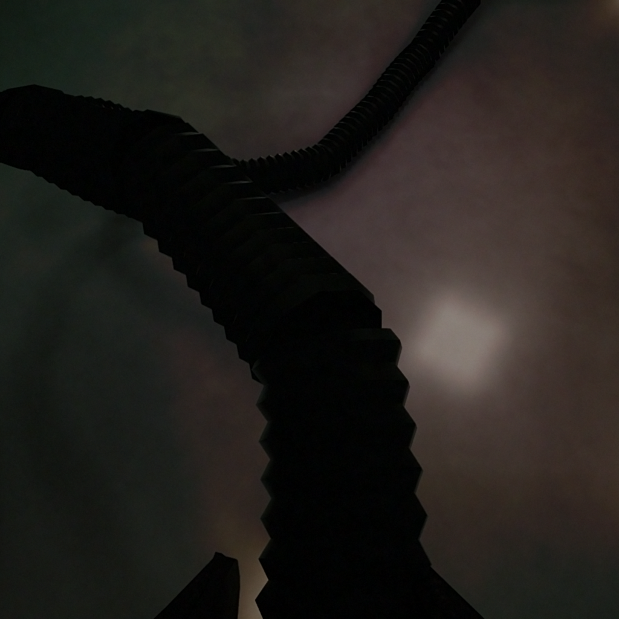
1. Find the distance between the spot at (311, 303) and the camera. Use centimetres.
The spot at (311, 303) lies at roughly 15.9 cm from the camera.
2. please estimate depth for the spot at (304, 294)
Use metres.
Measured from the camera, the spot at (304, 294) is 0.120 m away.
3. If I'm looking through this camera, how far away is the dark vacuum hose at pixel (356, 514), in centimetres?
Relative to the camera, the dark vacuum hose at pixel (356, 514) sits at a depth of 10.0 cm.
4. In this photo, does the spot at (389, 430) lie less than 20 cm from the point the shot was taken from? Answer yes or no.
Yes
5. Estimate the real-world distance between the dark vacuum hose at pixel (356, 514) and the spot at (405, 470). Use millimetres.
distance from the dark vacuum hose at pixel (356, 514) to the spot at (405, 470) is roughly 14 mm
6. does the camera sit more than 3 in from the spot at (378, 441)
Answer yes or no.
Yes
